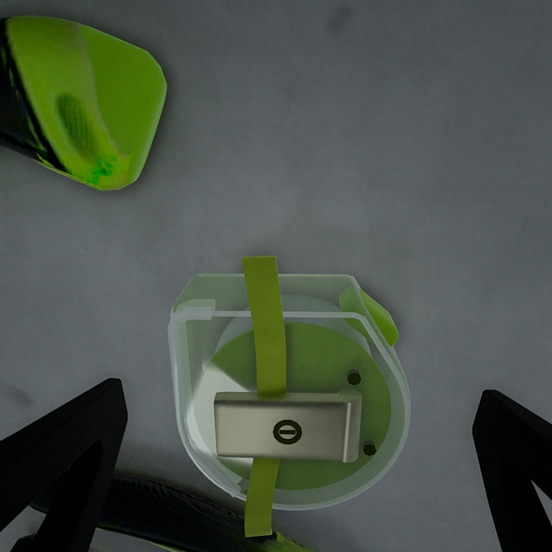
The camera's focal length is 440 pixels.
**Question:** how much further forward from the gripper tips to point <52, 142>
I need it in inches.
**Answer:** Estimated 0.6 inches.

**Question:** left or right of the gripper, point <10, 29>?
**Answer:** Left!

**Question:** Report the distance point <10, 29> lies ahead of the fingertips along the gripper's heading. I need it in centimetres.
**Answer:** 2.0 centimetres along the approach axis.

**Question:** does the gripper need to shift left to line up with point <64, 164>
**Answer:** Yes

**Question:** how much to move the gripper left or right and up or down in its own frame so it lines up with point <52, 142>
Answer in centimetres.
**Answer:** It's 5.5 centimetres to the left and 6.0 centimetres up.

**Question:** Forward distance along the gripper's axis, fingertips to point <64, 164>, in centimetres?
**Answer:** 1.6 centimetres from the fingertips.

